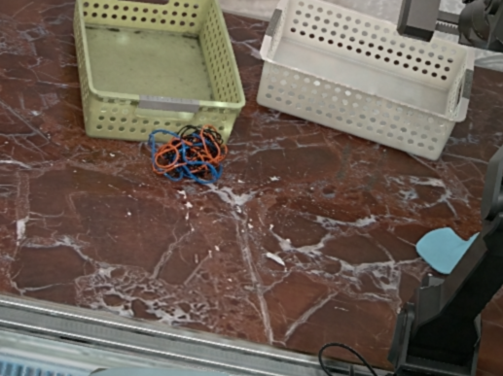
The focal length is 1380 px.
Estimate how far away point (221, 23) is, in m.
1.957
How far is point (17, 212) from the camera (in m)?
1.669
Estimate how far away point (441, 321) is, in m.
1.451
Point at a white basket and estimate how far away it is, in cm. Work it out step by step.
Position in the image: (299, 67)
Opposite edges: (262, 43), (466, 108)
Apparent span = √((466 − 262)² + (108 − 43)²) = 214 px
Real span ≈ 29.7 cm
Depth = focal length × real span / apparent span = 1380 × 29.7 / 214 = 191.5 cm
